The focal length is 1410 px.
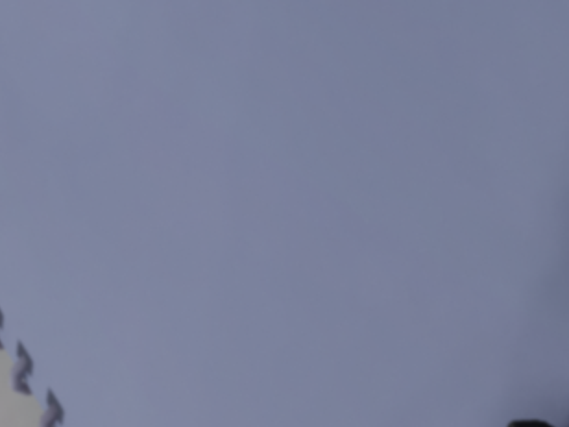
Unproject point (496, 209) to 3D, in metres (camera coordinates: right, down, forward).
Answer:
(0.016, 0.000, 0.110)

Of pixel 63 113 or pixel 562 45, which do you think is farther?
pixel 63 113

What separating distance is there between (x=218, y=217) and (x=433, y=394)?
0.110ft

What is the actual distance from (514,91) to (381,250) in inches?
1.00

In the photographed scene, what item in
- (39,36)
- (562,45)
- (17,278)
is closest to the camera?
(562,45)

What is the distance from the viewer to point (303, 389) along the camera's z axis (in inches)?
5.66

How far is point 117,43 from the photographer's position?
153mm

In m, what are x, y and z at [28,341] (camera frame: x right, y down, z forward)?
(-0.038, 0.019, 0.207)

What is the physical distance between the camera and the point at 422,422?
0.420ft

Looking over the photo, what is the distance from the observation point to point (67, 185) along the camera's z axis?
0.177 metres

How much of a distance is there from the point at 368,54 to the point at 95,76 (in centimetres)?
5.2

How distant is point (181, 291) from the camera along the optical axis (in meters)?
0.160

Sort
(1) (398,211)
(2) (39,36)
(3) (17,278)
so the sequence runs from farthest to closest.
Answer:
(3) (17,278) → (2) (39,36) → (1) (398,211)

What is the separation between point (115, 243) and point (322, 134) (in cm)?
5.2

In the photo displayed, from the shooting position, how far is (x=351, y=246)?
0.420ft

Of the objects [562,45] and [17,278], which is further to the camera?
[17,278]

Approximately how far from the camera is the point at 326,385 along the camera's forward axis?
0.140 meters

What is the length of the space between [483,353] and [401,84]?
0.023 meters

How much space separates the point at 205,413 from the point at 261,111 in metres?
0.046

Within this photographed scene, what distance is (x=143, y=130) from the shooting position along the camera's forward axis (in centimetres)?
15.5

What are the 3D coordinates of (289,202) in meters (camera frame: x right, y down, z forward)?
(0.000, -0.001, 0.135)

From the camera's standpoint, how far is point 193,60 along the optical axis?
14.1 centimetres

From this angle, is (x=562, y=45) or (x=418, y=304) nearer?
(x=562, y=45)
